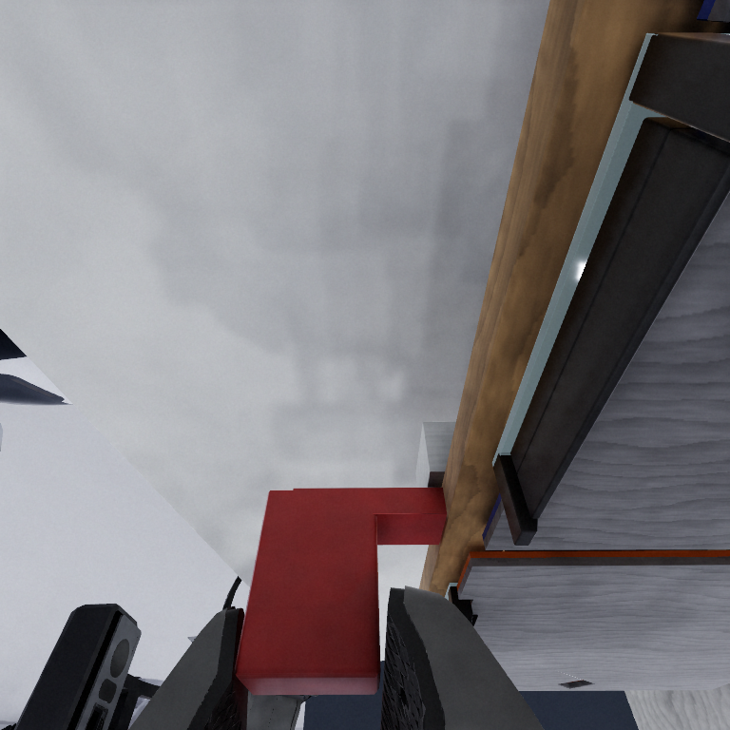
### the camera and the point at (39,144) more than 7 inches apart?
No.

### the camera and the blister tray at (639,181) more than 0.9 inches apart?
Yes.

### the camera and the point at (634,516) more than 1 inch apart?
Yes.

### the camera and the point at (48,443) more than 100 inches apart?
No.

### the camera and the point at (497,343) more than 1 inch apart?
Yes.

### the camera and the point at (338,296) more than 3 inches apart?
Yes.

